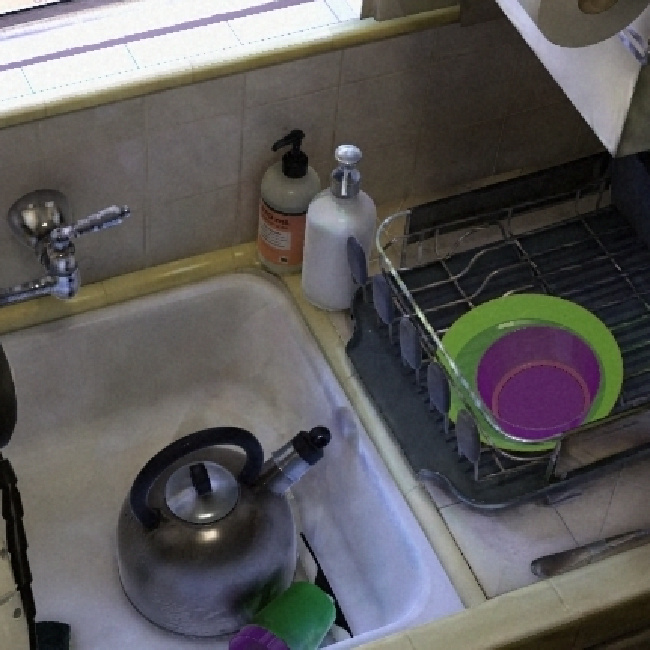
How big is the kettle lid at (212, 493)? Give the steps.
Actual span ≈ 7.6 cm
Endpoints: (164, 493), (239, 493)
Apparent span = 239 - 164 = 75 px
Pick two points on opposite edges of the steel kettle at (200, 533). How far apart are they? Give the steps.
Actual span ≈ 18.5 cm
Endpoints: (116, 533), (295, 533)
Apparent span = 295 - 116 = 179 px
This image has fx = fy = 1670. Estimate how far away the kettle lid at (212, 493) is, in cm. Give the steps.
Distance = focal length · actual span / apparent span = 1670 · 7.6 / 75 = 169.2 cm
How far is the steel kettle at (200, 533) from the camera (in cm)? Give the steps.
Distance = focal length · actual span / apparent span = 1670 · 18.5 / 179 = 172.6 cm
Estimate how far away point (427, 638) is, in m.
1.553
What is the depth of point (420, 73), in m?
1.792
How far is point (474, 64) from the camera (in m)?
1.815
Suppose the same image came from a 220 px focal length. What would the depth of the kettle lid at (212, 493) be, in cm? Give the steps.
Distance = focal length · actual span / apparent span = 220 · 7.6 / 75 = 22.3 cm
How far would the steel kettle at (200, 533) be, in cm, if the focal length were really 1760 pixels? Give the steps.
Distance = focal length · actual span / apparent span = 1760 · 18.5 / 179 = 181.9 cm
